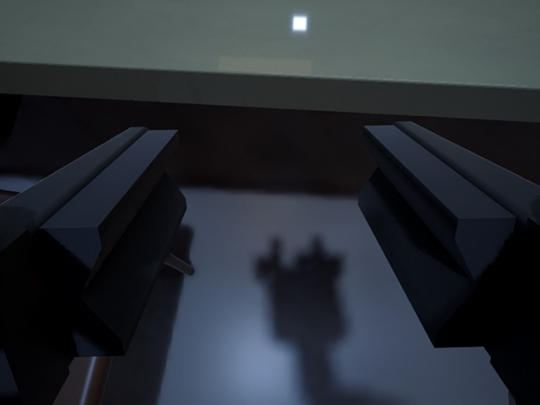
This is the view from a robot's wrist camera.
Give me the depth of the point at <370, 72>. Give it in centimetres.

~25.3 centimetres

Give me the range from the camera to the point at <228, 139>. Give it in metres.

~1.071 metres

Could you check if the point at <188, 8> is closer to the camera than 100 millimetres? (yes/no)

no

